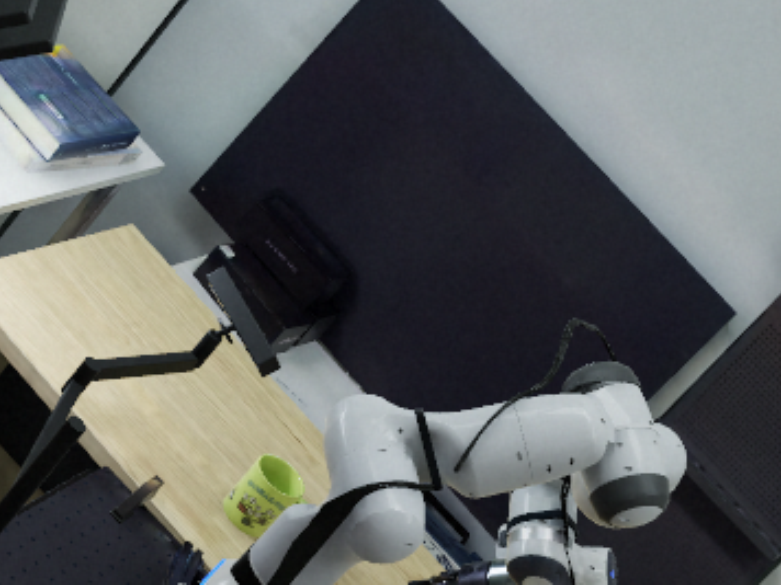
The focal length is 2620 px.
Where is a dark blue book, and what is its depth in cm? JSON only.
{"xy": [42, 95], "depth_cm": 434.5}
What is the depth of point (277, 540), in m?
3.356
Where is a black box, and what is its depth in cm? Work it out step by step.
Location: (295, 270)
Endpoints: (252, 208), (333, 293)
Apparent size = √((333 - 252)² + (293 - 208)²) = 117 px
True size ≈ 21.3 cm
Distance = focal length × true size / apparent size = 2620 × 21.3 / 117 = 477.0 cm
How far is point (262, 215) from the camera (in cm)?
473.9
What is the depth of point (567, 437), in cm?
327.4
